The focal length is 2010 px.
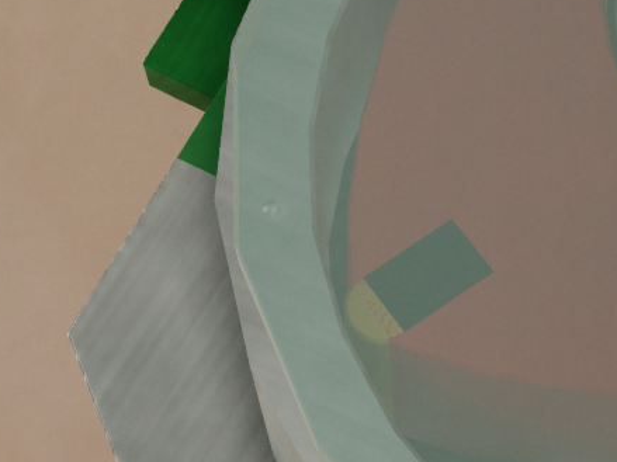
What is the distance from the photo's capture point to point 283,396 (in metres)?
0.15

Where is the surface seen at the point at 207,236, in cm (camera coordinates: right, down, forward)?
(-0.9, 0.1, 18.7)

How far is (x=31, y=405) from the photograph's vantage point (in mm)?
362

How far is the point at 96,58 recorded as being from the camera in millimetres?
389

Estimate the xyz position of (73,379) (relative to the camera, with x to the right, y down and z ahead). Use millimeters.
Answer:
(-43, 27, 363)

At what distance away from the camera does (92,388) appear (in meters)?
0.18

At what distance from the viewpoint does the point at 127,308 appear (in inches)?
7.27

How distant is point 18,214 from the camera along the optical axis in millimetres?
377

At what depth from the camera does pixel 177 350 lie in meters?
0.18

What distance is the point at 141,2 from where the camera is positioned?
1.289 feet

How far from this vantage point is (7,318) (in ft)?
1.21

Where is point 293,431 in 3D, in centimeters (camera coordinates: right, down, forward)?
(-0.1, 1.5, 15.3)
